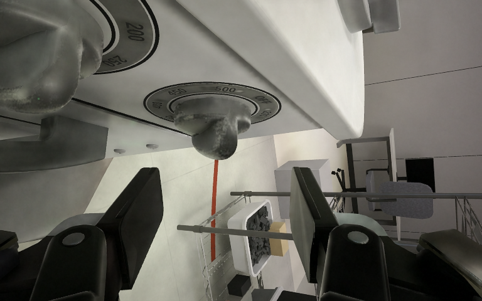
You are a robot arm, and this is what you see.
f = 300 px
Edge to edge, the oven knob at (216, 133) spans 3.1 centimetres.
